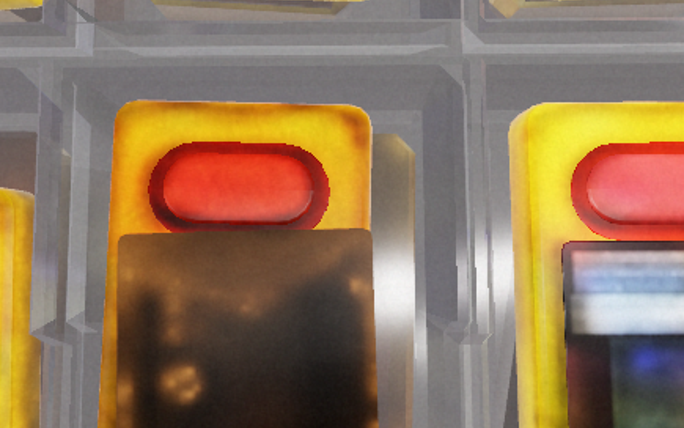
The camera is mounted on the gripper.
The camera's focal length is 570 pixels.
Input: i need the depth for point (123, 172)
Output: 0.124 m
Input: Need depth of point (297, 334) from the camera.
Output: 0.122 m
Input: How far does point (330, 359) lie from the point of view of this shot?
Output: 0.122 m
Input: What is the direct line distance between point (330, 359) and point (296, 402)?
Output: 0.011 m
